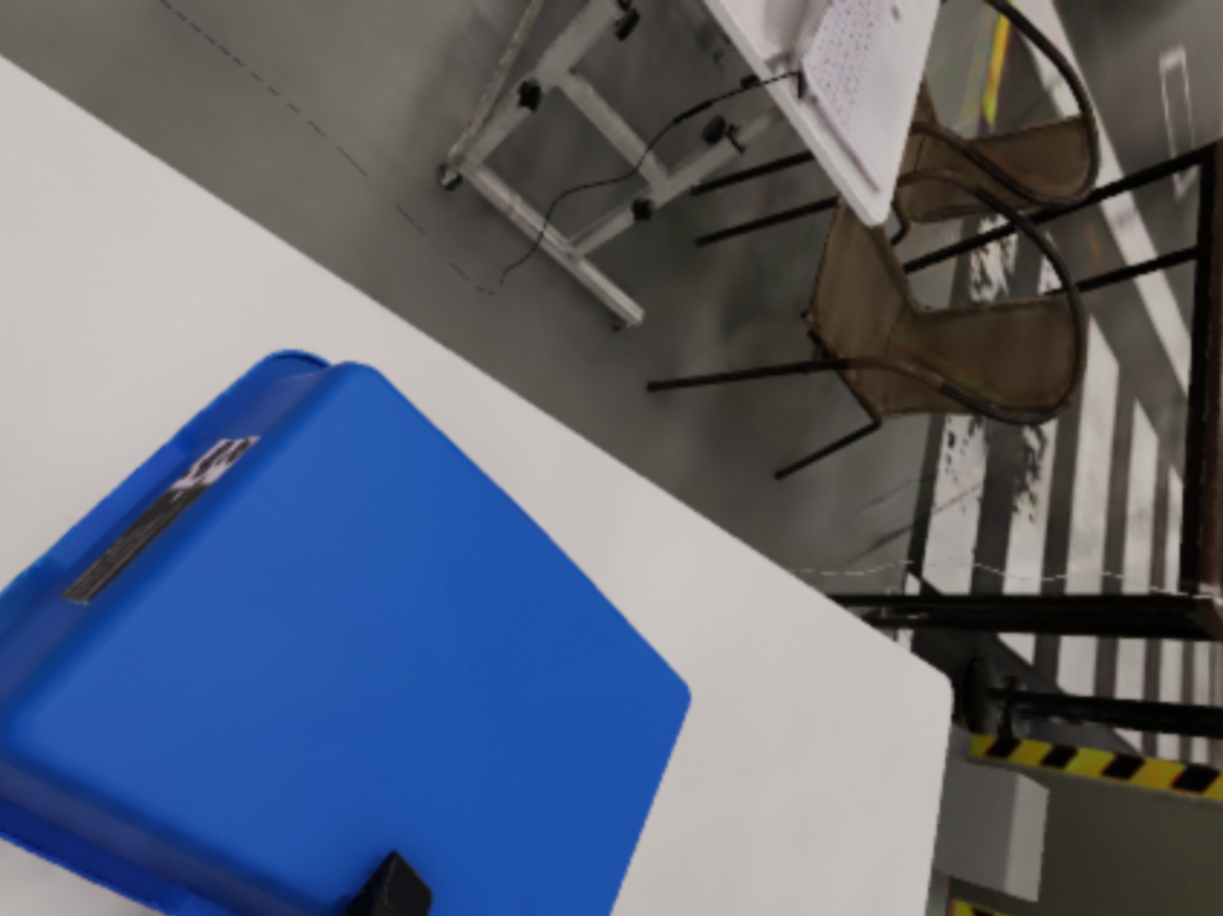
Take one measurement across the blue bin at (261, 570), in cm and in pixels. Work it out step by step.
Physical size ≈ 29.8 cm
Edge pixels: (56, 543), (647, 816)
Size in pixels = sqrt((647 - 56)^2 + (816 - 543)^2) = 651 px
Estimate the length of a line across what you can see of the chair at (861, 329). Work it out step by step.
Physical size ≈ 51.3 cm
Edge pixels: (834, 197), (881, 424)
Size in pixels = sqrt((881 - 834)^2 + (424 - 197)^2) = 232 px
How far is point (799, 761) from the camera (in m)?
0.741
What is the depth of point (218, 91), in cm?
110.5
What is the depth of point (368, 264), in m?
1.250
